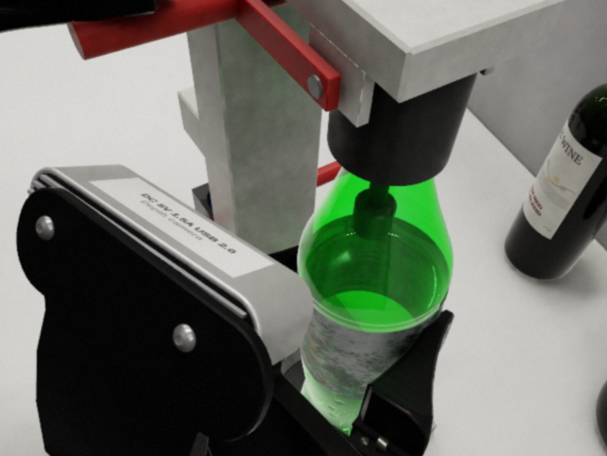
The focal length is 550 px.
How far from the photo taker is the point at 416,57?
114 mm

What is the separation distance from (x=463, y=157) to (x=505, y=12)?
440 millimetres

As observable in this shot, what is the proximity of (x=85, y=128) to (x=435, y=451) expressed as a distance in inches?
17.10

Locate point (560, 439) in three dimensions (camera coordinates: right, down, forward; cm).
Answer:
(18.0, 14.7, 37.1)

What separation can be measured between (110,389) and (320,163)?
42.5 cm

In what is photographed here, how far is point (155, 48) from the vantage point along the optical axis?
0.641 metres

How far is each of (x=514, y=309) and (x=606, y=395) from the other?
0.307ft

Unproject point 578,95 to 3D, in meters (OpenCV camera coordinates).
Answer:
(0.232, -0.111, 0.457)

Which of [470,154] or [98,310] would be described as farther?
[470,154]

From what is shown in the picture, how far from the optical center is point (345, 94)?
0.461 ft

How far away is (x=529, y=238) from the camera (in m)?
0.429

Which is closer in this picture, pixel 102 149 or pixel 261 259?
pixel 261 259

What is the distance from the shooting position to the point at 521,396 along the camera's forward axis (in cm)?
39.0

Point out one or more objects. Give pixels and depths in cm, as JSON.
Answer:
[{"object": "dark wine bottle", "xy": [599, 164], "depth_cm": 35.2}]

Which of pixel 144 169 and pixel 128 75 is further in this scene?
pixel 128 75

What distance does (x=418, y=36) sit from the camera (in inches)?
4.56

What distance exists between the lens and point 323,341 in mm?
223

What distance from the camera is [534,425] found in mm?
376
